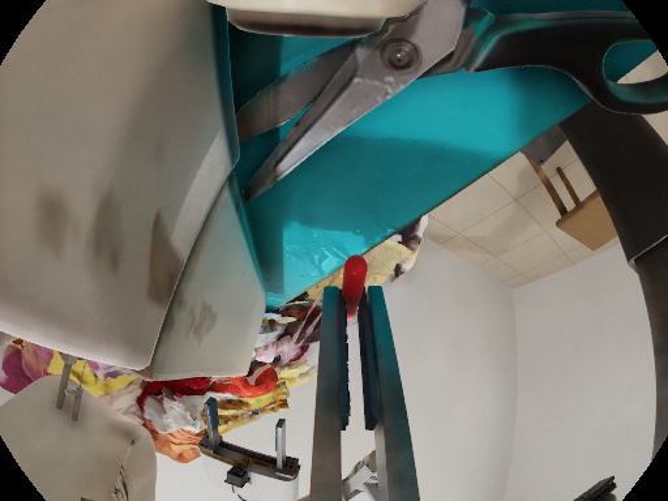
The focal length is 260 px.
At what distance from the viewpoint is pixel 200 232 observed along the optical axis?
7.8 centimetres

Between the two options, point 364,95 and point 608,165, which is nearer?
point 364,95

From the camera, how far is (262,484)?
0.270 metres

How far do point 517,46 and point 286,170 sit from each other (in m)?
0.095

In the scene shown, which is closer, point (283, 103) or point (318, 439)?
point (318, 439)

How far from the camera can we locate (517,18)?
3.6 cm

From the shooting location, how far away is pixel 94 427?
0.101m

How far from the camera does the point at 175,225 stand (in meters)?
0.062

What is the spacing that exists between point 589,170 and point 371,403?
1.463 ft

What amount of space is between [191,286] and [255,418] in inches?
32.28

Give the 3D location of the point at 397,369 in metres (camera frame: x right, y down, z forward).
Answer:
(0.020, 0.037, 0.075)

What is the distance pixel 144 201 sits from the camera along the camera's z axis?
0.046m

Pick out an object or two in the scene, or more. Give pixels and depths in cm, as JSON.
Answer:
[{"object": "red-orange cloth", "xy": [268, 377], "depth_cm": 61.6}, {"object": "red seam ripper", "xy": [354, 264], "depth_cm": 8.3}, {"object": "stool", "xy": [596, 232], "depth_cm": 60.7}, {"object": "white cloth", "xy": [166, 406], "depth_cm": 46.2}]

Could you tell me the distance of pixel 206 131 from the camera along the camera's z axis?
65 mm

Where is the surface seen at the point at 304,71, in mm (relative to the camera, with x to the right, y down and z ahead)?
(-9, -55, 68)

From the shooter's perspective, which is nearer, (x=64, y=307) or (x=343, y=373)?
(x=64, y=307)

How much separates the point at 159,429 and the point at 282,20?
2.504 feet

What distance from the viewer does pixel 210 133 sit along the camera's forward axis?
67mm
